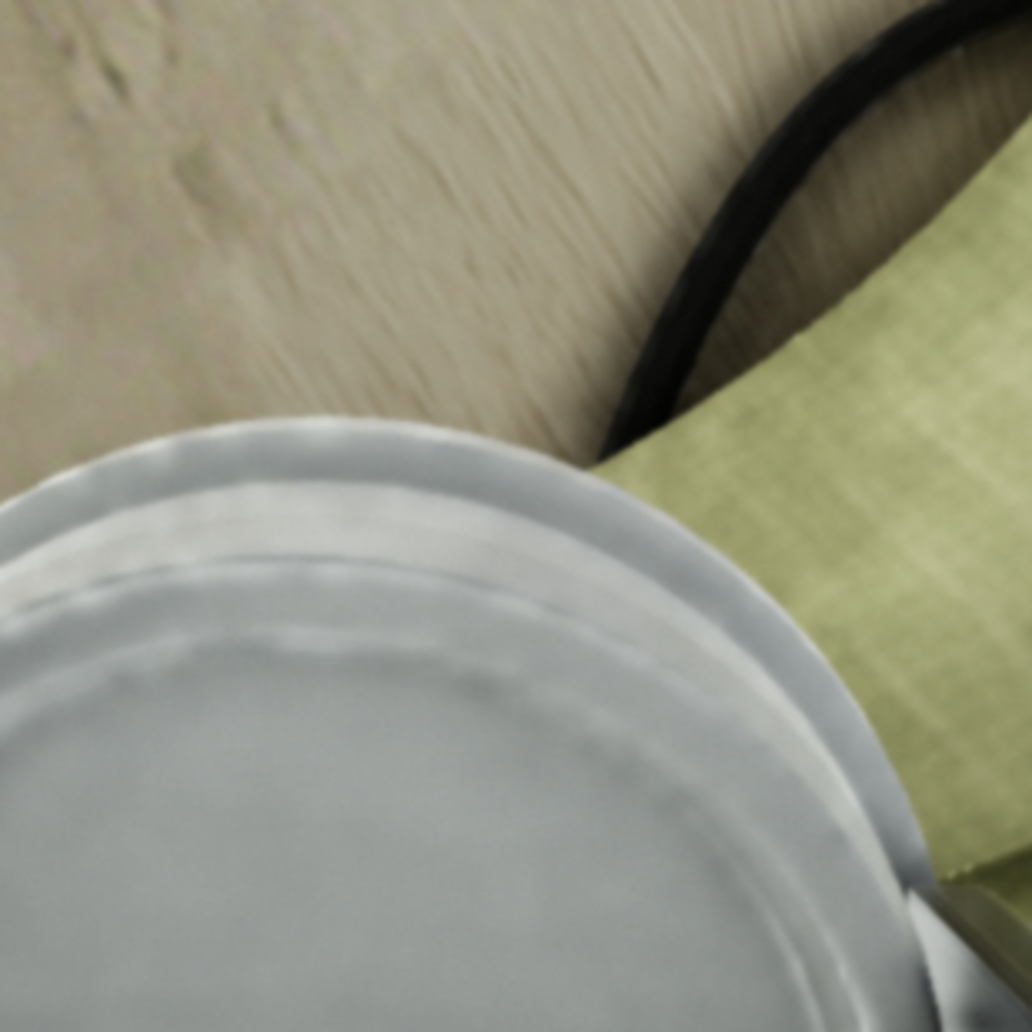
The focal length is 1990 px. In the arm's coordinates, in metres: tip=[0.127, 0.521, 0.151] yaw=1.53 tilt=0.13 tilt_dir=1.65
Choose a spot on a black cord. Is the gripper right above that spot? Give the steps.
Black cord: at (923, 41)
Spot straight below the gripper: (275, 808)
Error right in the picture ≈ 0.071 m
Error up in the picture ≈ 0.085 m
Picture right, in the arm's axes = (cos(yaw), sin(yaw)) = (cos(1.53), sin(1.53)) = (0.041, 0.999)
Picture up, in the arm's axes = (-sin(yaw), cos(yaw)) = (-0.999, 0.041)
Move = error right × picture right + error up × picture up = 0.071 × (0.041, 0.999) + 0.085 × (-0.999, 0.041) = (-0.082, 0.074) m
New position = tip + move = (0.127, 0.521) + (-0.082, 0.074) = (0.045, 0.595) m
Length of the move = √((-0.082)² + 0.074²) = 0.110 m
Lined up (within 0.02 m)? 0.110 ≥ 0.02, so no
